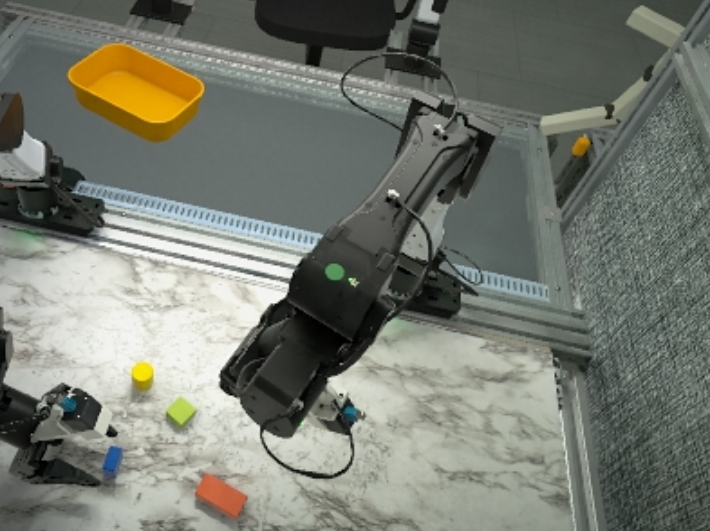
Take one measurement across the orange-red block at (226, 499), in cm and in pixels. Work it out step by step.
Real size ≈ 6.0 cm
Edges: (199, 484), (242, 508)
Size in pixels = √((242 − 199)² + (508 − 484)²) = 49 px
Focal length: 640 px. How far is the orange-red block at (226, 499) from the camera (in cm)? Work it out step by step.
Depth = focal length × real size ÷ size in pixels = 640 × 6.0 ÷ 49 = 78.4 cm
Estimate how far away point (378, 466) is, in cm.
86.0
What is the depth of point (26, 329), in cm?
93.8
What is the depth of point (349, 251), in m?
0.54
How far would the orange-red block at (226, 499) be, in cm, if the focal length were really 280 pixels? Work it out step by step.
Depth = focal length × real size ÷ size in pixels = 280 × 6.0 ÷ 49 = 34.3 cm
